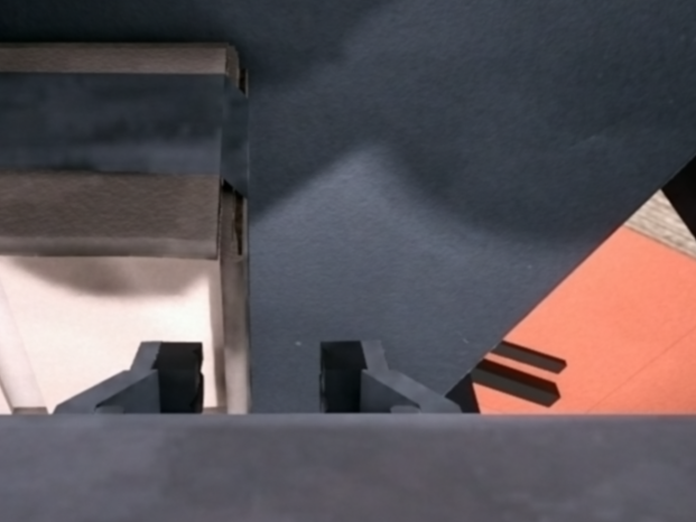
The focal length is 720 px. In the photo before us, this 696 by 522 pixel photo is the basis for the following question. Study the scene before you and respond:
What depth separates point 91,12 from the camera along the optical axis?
0.740 feet

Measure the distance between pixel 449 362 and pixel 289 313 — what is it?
0.085 meters

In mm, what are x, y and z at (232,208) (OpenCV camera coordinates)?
(-30, -13, 183)

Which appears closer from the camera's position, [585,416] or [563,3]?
[585,416]

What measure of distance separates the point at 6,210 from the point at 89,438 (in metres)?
0.077

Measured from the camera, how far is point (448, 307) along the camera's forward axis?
13.09 inches

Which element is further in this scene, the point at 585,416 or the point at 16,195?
the point at 16,195

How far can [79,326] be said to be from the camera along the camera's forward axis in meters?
0.306

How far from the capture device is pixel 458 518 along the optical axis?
4.09 inches

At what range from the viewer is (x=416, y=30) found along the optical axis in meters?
0.241

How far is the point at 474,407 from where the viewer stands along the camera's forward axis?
859 millimetres

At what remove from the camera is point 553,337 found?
143.6cm

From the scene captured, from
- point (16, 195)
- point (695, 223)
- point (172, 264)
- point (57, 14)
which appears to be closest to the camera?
point (16, 195)

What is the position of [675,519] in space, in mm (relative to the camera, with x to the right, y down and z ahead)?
(45, 35, 107)

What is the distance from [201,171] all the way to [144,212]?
0.063ft

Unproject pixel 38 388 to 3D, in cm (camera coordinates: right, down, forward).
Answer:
(-14.8, 6.1, 33.7)

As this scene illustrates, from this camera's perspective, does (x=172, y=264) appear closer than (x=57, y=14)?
No

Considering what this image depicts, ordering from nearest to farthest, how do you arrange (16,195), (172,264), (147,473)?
(147,473) < (16,195) < (172,264)

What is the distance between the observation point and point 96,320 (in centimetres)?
30.5

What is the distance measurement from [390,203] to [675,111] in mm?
107

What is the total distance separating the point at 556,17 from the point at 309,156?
0.316 feet

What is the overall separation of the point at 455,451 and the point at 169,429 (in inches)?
1.82

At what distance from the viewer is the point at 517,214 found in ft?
0.981
